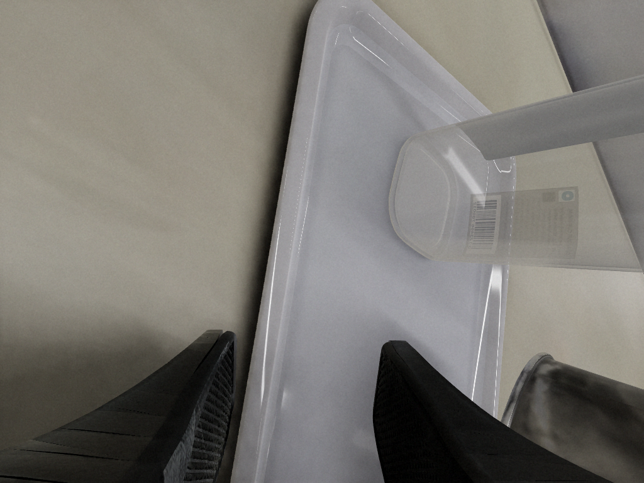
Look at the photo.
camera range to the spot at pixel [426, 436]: 7.9 centimetres.
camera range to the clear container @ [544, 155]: 17.0 centimetres.
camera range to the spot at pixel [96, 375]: 13.1 centimetres.
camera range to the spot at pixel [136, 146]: 14.0 centimetres.
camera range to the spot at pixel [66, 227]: 12.6 centimetres.
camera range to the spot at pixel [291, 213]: 16.7 centimetres.
